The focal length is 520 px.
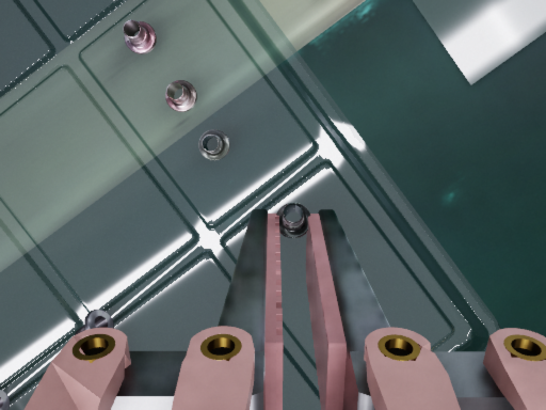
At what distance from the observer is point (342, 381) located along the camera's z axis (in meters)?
0.087

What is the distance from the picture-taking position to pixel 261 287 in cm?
10.0

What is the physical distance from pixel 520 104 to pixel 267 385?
0.122 m

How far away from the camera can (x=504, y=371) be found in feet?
0.231

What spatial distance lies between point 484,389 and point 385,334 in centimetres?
1.5

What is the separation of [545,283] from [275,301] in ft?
0.351

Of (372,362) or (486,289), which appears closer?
(372,362)

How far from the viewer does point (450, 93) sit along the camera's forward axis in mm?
158

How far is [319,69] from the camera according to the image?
0.519 ft

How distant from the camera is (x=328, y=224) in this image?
12.7cm

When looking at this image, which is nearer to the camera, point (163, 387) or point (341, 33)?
point (163, 387)

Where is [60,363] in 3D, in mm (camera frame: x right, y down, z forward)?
(-29, 22, 71)

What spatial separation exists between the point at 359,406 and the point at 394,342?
10 mm

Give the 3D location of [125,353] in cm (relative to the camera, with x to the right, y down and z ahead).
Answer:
(-2.1, 2.1, 7.4)

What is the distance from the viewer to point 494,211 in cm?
16.0

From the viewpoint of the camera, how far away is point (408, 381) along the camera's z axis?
6.8 centimetres

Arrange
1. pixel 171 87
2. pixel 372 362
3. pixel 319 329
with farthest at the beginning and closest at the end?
pixel 171 87 > pixel 319 329 > pixel 372 362
